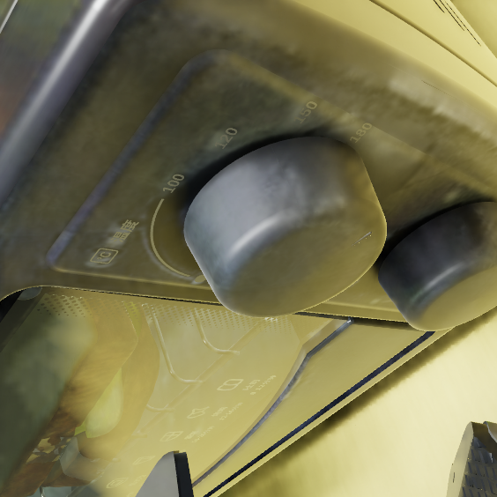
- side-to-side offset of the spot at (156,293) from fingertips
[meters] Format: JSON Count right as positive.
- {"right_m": -0.035}
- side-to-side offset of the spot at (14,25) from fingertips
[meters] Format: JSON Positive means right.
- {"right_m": -0.048}
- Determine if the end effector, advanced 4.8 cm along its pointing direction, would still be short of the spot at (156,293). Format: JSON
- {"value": false}
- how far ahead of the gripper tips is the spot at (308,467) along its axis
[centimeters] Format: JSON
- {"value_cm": 11.3}
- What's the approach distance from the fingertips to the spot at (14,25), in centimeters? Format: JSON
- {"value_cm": 1.4}
